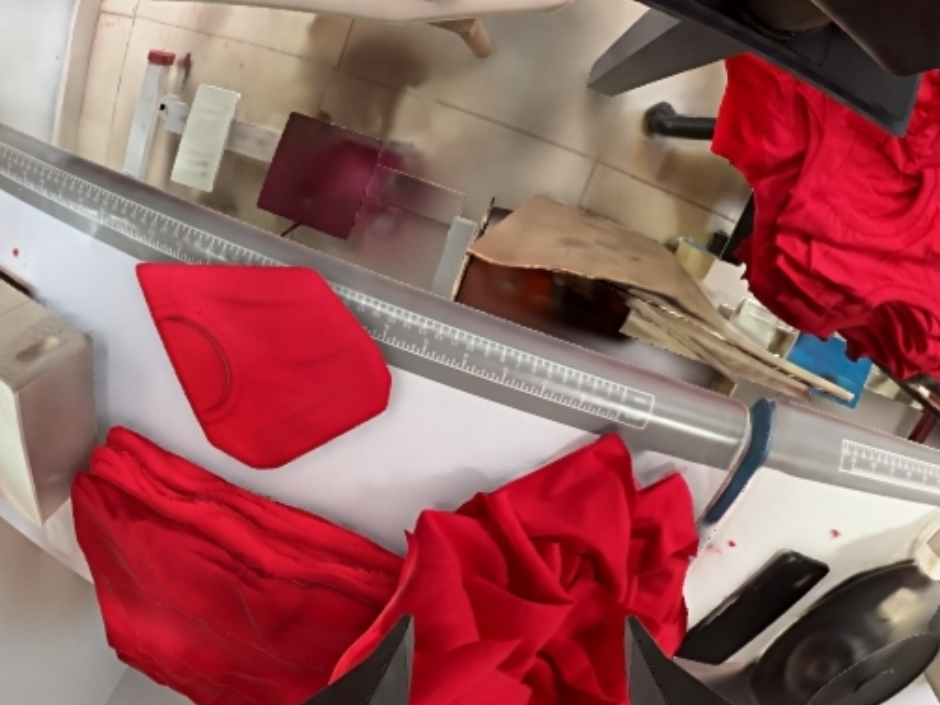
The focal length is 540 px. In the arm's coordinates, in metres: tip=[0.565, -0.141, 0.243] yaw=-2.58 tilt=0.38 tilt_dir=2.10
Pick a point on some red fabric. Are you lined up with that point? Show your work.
Red fabric: pixel (239, 344)
Spot straight below the gripper: (525, 386)
Error right in the image ≈ -0.185 m
Error up in the image ≈ 0.027 m
Image right, in the arm's axes = (cos(yaw), sin(yaw)) = (cos(-2.58), sin(-2.58)) = (-0.846, -0.533)
Image up, in the arm's axes = (-sin(yaw), cos(yaw)) = (0.533, -0.846)
Move = error right * image right + error up * image up = -0.185 * (-0.846, -0.533) + 0.027 * (0.533, -0.846) = (0.171, 0.076) m
Target = tip + move = (0.565, -0.141) + (0.171, 0.076) = (0.736, -0.065) m
Length of the move = sqrt(0.171^2 + 0.076^2) = 0.187 m
Lined up (within 0.02 m)? 0.187 >= 0.02, so no
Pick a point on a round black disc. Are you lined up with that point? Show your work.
Round black disc: pixel (799, 691)
Spot straight below the gripper: (525, 386)
Error right in the image ≈ 0.257 m
Error up in the image ≈ -0.313 m
Image right, in the arm's axes = (cos(yaw), sin(yaw)) = (cos(-2.58), sin(-2.58)) = (-0.846, -0.533)
Image up, in the arm's axes = (-sin(yaw), cos(yaw)) = (0.533, -0.846)
Move = error right * image right + error up * image up = 0.257 * (-0.846, -0.533) + (-0.313) * (0.533, -0.846) = (-0.384, 0.128) m
Target = tip + move = (0.565, -0.141) + (-0.384, 0.128) = (0.181, -0.013) m
Length of the move = sqrt((-0.384)^2 + 0.128^2) = 0.405 m
Lined up (within 0.02 m)? 0.405 >= 0.02, so no
